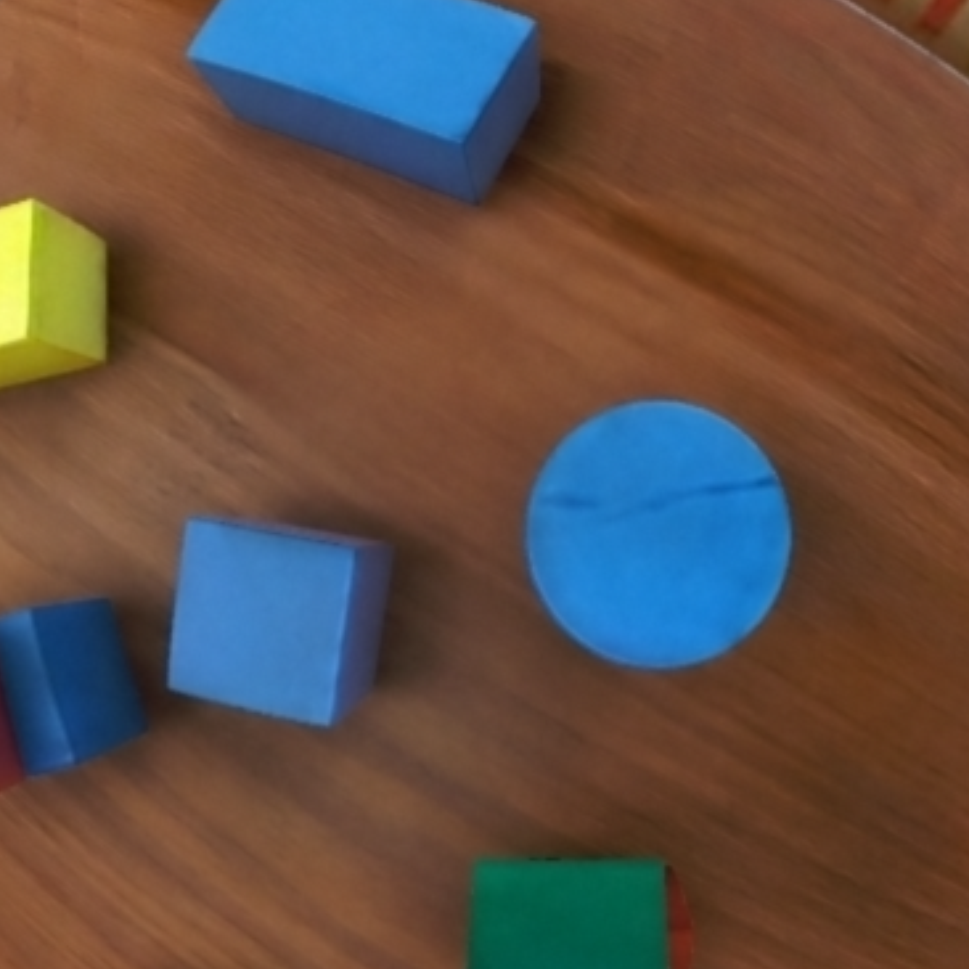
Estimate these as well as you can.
the blue cube @ (247, 628) distance from viewpoint	4.7 inches
the blue cylinder width	1.2 inches
